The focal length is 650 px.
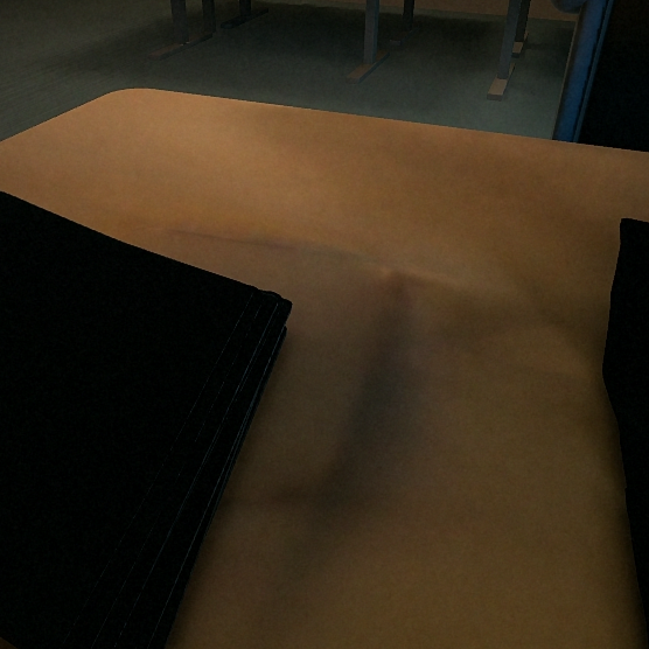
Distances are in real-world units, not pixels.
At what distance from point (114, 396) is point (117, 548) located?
0.059m

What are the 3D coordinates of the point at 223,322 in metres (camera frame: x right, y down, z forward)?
(-0.044, -0.001, 0.282)

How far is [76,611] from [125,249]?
0.572 feet

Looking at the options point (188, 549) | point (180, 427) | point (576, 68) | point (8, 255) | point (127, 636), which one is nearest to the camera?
point (127, 636)

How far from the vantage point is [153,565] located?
19.8 cm

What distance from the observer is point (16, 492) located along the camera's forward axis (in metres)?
0.195

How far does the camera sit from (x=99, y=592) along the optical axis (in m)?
0.183

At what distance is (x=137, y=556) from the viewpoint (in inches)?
7.67

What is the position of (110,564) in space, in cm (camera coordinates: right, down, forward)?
(-6.2, 6.9, 19.0)

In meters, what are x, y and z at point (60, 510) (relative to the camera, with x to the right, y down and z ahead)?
(-0.078, 0.055, 0.195)

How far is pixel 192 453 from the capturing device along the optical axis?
23.0 centimetres

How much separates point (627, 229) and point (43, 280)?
0.898ft

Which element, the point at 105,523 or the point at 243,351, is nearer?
the point at 105,523

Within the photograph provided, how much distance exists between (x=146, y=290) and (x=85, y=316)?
3.2 cm

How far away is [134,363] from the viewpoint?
25.0cm

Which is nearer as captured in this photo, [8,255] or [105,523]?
[105,523]

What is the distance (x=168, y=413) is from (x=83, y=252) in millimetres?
102

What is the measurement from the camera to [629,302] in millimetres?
313

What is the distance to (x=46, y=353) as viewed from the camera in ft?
0.790

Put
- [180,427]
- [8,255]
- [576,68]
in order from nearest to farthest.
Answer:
[180,427] → [8,255] → [576,68]

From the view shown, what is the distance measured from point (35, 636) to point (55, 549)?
0.024 metres

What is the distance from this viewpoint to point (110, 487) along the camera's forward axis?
0.677 feet

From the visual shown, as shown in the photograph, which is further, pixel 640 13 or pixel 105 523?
pixel 640 13
